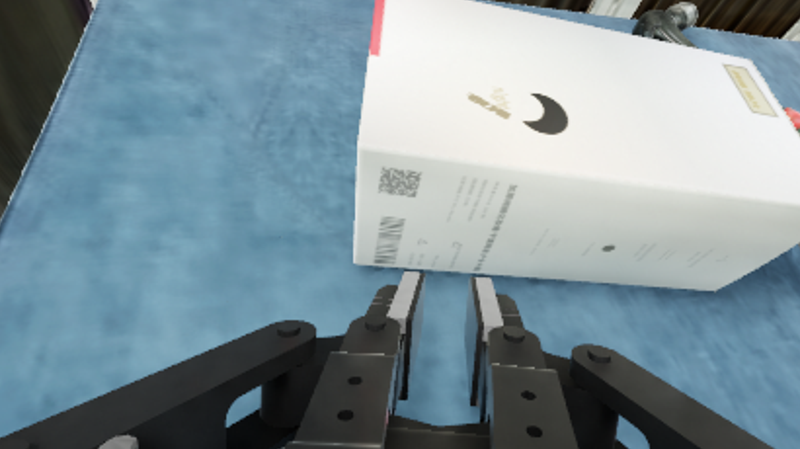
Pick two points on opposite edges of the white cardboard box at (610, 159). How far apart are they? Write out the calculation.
Physical size ≈ 12.3 cm
Edge pixels: (601, 282), (620, 33)
Size in pixels = √((620 - 601)² + (282 - 33)²) = 250 px
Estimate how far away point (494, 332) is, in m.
0.11
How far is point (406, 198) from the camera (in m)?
0.18
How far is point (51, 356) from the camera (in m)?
0.17
